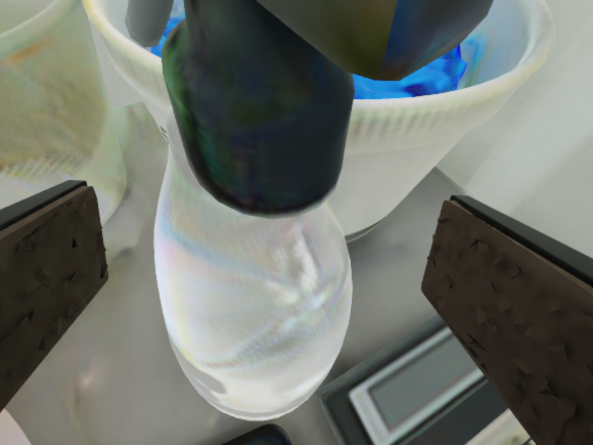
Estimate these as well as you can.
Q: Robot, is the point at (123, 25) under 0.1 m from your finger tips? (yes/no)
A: no
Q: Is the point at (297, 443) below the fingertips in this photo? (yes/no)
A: Yes.
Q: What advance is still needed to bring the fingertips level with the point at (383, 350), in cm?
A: It's 5.4 cm.
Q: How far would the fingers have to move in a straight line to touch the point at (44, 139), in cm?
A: Around 13.5 cm to the point at (44, 139).
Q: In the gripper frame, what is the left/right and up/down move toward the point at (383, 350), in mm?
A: The gripper should go 57 mm to the right and 84 mm down.
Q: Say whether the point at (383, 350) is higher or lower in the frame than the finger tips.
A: The point at (383, 350) is lower in the frame.
